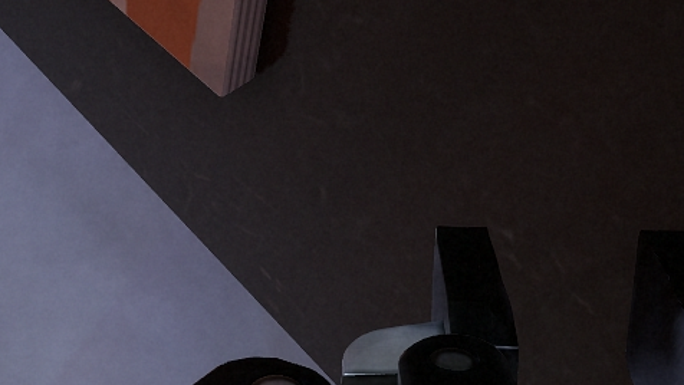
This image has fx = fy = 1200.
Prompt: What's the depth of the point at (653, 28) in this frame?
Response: Close to 0.204 m.

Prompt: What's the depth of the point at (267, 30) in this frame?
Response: Close to 0.283 m.

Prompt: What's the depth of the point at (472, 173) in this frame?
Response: Close to 0.260 m.

